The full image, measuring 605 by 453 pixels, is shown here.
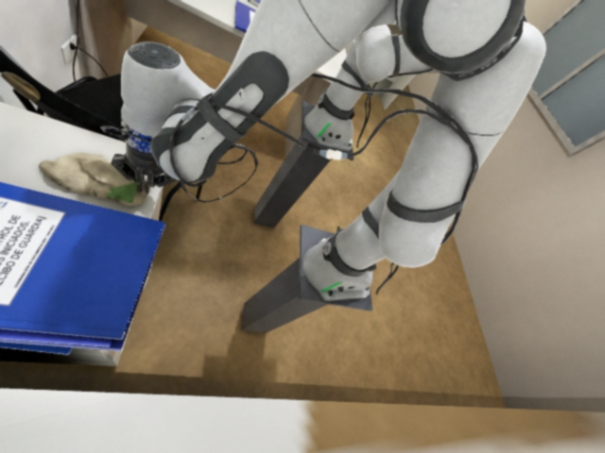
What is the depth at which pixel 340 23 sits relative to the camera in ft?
1.01

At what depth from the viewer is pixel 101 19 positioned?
1.29 metres

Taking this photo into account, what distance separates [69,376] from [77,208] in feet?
2.78

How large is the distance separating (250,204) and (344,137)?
0.81 meters

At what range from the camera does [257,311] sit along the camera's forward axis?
1.16 m

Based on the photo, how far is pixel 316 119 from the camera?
1.03 metres

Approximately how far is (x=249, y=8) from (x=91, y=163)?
110.6 centimetres

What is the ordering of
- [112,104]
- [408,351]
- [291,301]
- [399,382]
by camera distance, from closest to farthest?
[291,301], [112,104], [399,382], [408,351]

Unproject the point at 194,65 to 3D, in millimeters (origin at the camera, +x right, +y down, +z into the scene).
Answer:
(-803, -1196, 2040)

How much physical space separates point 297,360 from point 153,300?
0.74 m

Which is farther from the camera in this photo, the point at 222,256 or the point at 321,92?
the point at 321,92

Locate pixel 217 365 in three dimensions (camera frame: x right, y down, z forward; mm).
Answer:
(-371, 612, 1207)

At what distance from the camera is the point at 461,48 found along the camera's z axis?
25.6 cm

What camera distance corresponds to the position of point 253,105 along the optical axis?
0.35m

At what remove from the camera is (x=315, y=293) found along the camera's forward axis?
0.74 m

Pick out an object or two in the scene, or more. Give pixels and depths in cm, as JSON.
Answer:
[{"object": "blue ledger book", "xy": [7, 336], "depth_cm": 39.9}, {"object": "beige cloth", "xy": [109, 182], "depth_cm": 63.8}]

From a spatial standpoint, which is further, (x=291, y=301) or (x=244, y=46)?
(x=291, y=301)

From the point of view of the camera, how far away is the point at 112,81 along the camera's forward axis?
1110 mm
